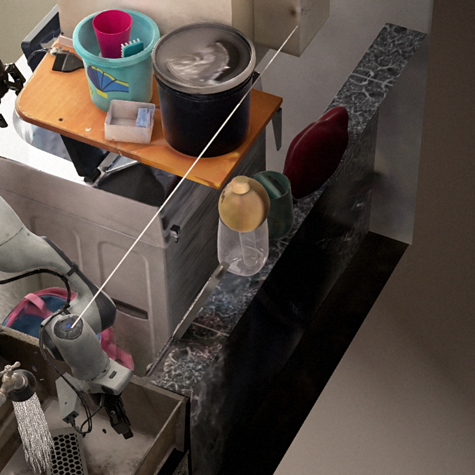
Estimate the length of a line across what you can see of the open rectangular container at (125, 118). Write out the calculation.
Real size ≈ 10.9 cm
Edge pixels: (105, 119), (153, 124)
Size in pixels = √((153 - 105)² + (124 - 119)²) = 48 px
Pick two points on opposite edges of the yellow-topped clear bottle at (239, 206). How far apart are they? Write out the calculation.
Real size ≈ 12.6 cm
Edge pixels: (219, 212), (269, 199)
Size in pixels = √((269 - 219)² + (212 - 199)²) = 52 px
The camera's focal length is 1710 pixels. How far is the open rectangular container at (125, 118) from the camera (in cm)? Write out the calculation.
Depth = focal length · real size / size in pixels = 1710 · 10.9 / 48 = 388.3 cm
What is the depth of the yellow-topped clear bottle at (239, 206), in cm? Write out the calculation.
Depth = focal length · real size / size in pixels = 1710 · 12.6 / 52 = 414.3 cm
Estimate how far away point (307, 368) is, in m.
5.174
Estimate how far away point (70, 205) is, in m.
4.438
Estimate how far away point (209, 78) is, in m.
3.687
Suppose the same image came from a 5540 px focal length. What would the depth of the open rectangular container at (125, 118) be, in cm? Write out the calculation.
Depth = focal length · real size / size in pixels = 5540 · 10.9 / 48 = 1258.0 cm
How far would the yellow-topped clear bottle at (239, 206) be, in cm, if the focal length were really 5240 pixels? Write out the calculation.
Depth = focal length · real size / size in pixels = 5240 · 12.6 / 52 = 1269.7 cm
